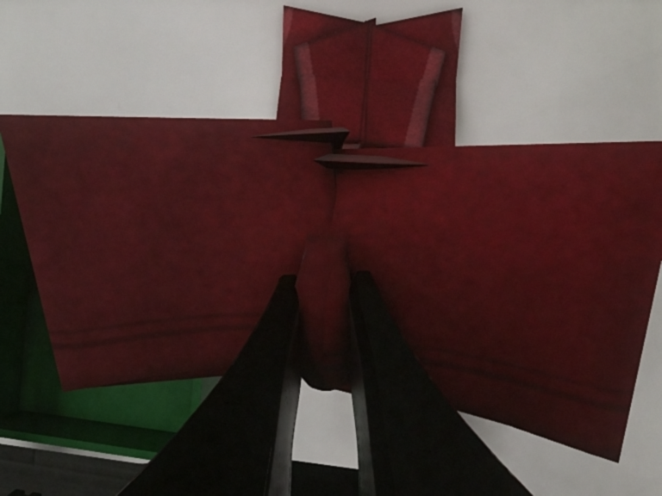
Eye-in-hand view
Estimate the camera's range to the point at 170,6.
36.4 centimeters
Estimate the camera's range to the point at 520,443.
33.8 centimeters
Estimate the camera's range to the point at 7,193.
34.4 centimeters
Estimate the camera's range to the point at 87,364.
10.3 centimeters
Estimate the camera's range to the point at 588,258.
8.2 centimeters
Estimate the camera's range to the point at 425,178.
9.6 centimeters
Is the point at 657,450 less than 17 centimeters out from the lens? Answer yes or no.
no
